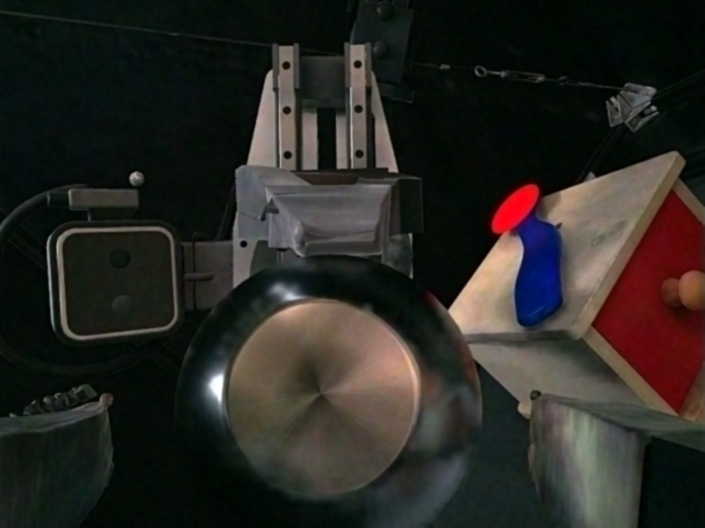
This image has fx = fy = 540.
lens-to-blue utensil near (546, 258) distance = 13.1 in
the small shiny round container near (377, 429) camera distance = 2.8 in
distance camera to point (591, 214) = 14.4 in
